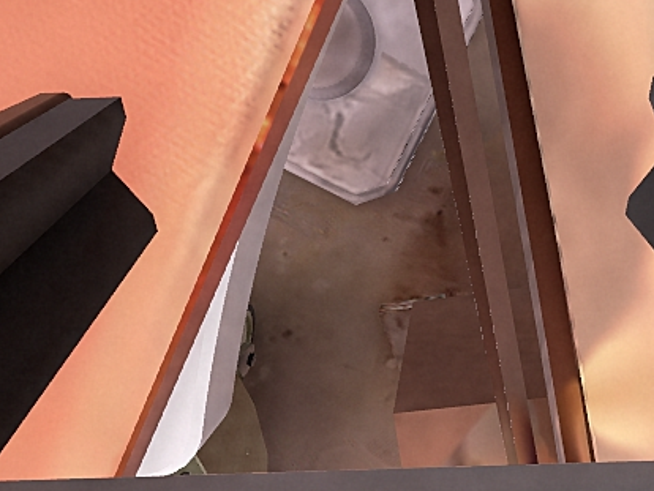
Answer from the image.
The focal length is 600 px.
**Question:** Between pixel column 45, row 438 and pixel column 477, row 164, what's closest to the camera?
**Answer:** pixel column 45, row 438

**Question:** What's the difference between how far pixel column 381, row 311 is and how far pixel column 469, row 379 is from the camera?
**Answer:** 0.431 m

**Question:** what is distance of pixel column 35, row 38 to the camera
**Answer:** 0.145 m

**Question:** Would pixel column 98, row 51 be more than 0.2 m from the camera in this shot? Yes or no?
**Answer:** no

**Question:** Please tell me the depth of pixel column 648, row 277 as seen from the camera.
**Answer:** 0.272 m

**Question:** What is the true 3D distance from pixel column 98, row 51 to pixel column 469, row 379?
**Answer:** 0.342 m

